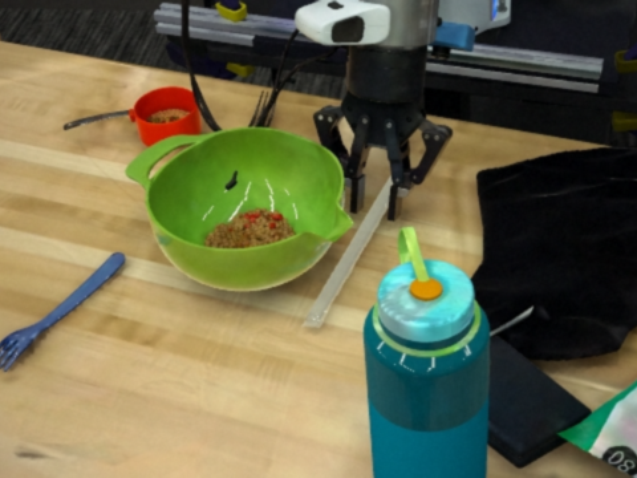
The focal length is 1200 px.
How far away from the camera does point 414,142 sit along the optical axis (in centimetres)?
131.3

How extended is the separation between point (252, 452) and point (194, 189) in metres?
0.313

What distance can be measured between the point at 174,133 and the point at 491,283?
1.344ft

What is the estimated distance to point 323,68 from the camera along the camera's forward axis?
1562 millimetres

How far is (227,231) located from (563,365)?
36.0cm

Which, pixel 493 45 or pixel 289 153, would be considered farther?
pixel 493 45

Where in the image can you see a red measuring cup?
(145,104)

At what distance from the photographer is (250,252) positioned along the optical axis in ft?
3.496

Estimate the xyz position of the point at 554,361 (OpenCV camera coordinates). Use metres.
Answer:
(0.207, 0.108, 1.060)

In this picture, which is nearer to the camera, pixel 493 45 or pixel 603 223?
pixel 603 223

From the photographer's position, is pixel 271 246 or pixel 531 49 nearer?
pixel 271 246

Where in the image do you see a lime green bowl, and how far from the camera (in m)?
[295, 177], 1.216 m

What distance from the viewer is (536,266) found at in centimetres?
112.2

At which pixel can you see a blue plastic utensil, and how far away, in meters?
[17,341], 1.112 meters

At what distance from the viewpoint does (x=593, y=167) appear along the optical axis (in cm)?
123.0

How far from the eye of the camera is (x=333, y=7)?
110.4cm

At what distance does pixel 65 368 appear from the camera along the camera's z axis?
3.607ft

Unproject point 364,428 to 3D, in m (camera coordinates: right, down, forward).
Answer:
(0.039, 0.160, 1.021)

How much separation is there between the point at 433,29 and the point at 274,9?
539 mm

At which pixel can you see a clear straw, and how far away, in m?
(370, 219), 1.203 m

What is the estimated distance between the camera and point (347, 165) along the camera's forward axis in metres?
1.198
